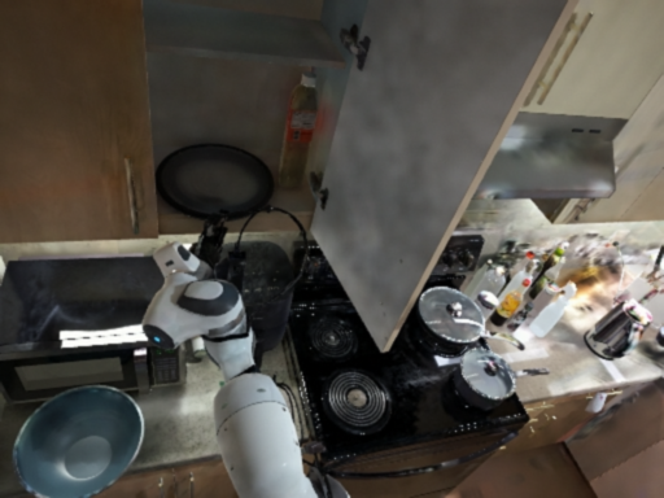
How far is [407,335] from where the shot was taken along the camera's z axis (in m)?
1.731

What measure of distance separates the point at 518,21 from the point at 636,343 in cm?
165.3

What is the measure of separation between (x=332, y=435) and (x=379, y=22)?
44.58 inches

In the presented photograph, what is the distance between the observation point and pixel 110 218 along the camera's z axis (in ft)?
3.327

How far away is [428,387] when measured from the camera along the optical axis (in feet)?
5.209

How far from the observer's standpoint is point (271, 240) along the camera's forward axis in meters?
1.619

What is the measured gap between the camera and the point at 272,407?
2.133 ft

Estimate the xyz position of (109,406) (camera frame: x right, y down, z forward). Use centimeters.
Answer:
(-63.4, 44.9, 130.6)

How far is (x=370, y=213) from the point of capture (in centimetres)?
94.4

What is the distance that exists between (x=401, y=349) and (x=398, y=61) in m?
1.135

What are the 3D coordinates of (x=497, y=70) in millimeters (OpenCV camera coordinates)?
(220, -237, 609)

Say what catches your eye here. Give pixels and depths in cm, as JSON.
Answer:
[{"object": "kettle", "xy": [606, 335], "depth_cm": 187.6}, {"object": "lidded pot", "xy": [481, 362], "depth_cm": 156.5}, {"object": "blue bowl", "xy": [95, 442], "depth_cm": 128.3}, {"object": "white bottle", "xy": [540, 330], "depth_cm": 191.0}, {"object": "open cabinet door", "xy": [414, 78], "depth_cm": 75.8}]

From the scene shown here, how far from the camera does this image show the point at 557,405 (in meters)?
1.942

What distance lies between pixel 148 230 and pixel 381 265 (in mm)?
550

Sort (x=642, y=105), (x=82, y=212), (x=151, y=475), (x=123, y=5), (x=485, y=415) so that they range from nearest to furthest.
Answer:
(x=123, y=5)
(x=82, y=212)
(x=642, y=105)
(x=151, y=475)
(x=485, y=415)

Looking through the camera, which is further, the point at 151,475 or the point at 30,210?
the point at 151,475

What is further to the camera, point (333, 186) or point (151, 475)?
point (151, 475)

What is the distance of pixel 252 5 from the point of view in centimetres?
105.0
